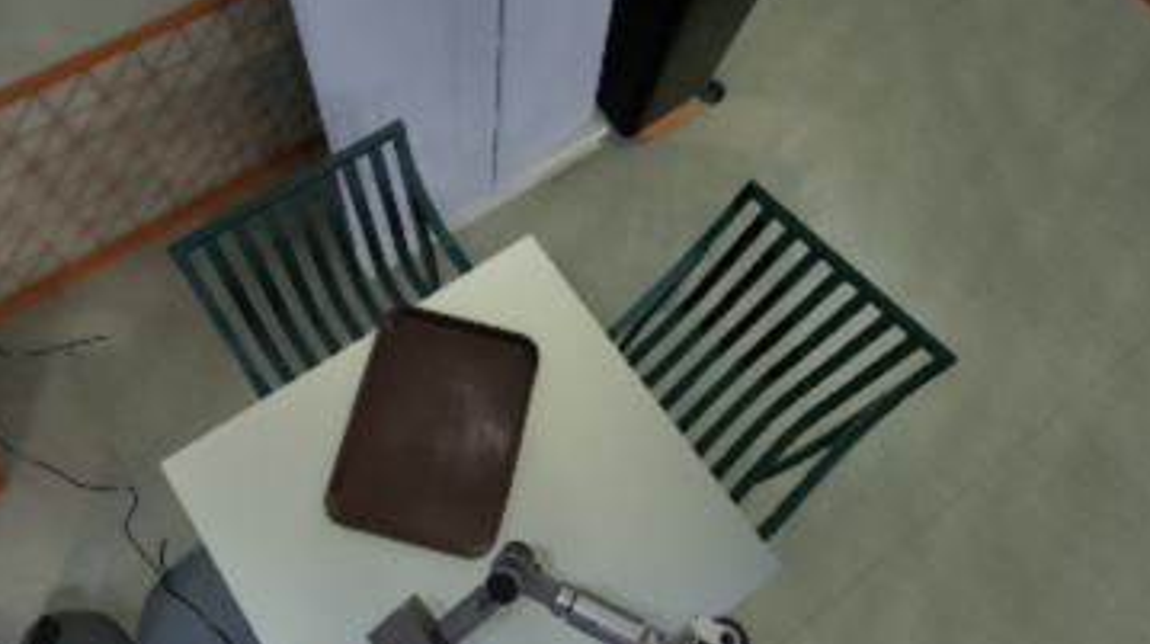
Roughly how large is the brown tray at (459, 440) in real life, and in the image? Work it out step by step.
Real size ≈ 41.8 cm
Edges: (404, 544), (464, 317)
Size in the image = √((464 - 404)² + (544 - 317)²) = 235 px
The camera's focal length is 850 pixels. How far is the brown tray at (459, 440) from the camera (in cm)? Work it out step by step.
Distance = focal length · real size / size in the image = 850 · 41.8 / 235 = 151.2 cm
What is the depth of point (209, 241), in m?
1.61
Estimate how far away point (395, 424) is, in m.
1.53
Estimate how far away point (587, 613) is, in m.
1.15
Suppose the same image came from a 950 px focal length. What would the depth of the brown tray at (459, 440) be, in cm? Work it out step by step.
Distance = focal length · real size / size in the image = 950 · 41.8 / 235 = 169.0 cm
